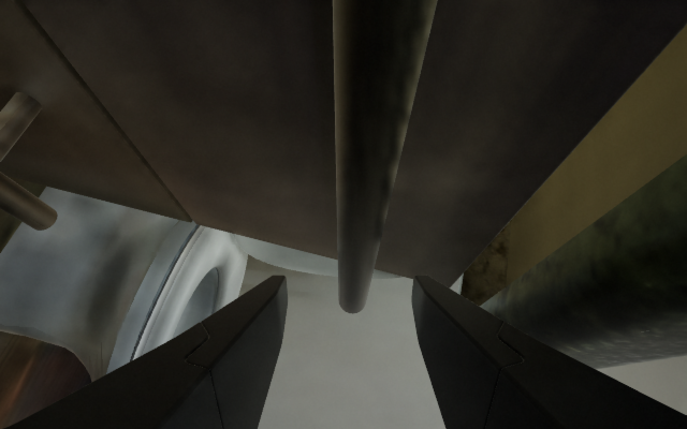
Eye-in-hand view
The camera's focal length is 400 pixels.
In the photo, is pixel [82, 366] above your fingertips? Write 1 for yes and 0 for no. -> 0.
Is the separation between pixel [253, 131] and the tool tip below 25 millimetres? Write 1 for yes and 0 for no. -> 0
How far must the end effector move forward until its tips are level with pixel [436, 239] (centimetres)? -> About 2.9 centimetres.
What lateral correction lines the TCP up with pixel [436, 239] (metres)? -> Best guess: 0.032 metres to the right.
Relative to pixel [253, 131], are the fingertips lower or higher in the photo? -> In the photo, the fingertips appear lower than pixel [253, 131].
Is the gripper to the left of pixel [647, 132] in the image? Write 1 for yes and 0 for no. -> 1
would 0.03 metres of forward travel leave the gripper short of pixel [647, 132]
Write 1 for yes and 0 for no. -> 0
